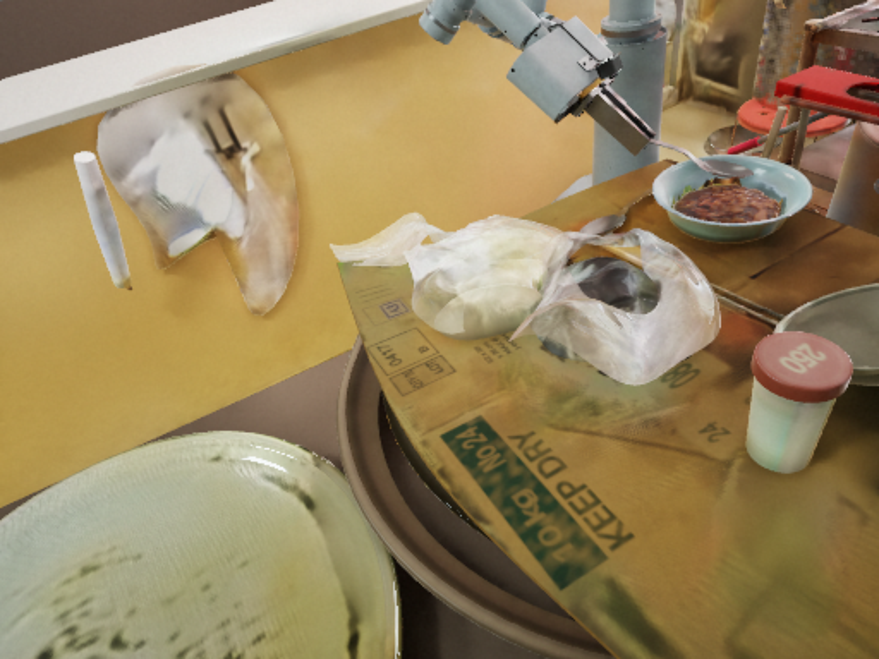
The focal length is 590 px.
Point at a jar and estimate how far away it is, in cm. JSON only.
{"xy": [787, 411], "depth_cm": 44.8}
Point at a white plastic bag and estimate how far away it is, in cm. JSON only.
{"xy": [191, 134], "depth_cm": 129.0}
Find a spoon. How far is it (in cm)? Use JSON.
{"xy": [740, 172], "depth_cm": 71.9}
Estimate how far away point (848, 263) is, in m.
0.65
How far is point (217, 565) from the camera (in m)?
0.60
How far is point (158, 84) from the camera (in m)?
1.23
